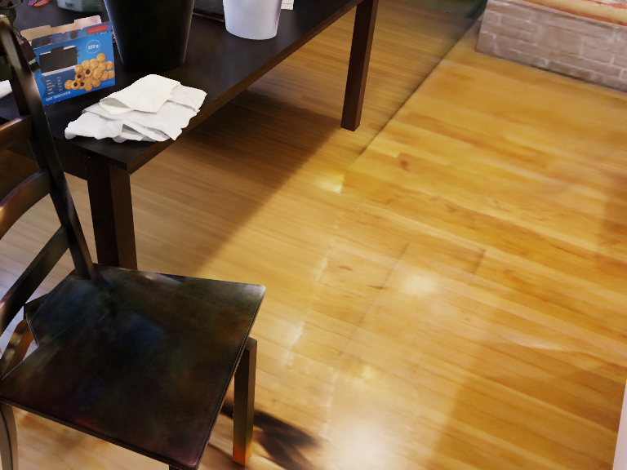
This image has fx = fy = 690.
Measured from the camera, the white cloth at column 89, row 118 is 1.59 m away.
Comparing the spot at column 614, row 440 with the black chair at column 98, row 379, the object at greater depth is the spot at column 614, row 440.
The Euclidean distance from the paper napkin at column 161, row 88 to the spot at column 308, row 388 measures 0.94 m.
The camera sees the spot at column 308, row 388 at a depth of 2.02 m.
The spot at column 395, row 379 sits 2.08 m from the camera.
